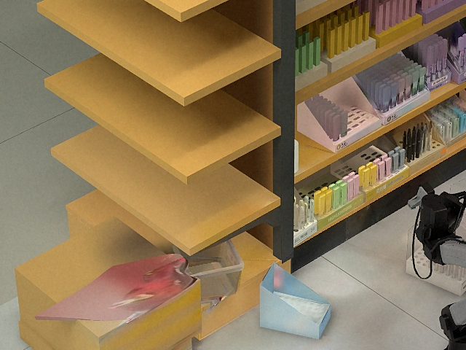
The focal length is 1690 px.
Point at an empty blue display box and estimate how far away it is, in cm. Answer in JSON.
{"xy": [293, 305], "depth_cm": 438.1}
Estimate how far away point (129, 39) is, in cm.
406.5
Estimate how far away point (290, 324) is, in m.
4.34
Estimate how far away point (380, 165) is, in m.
4.58
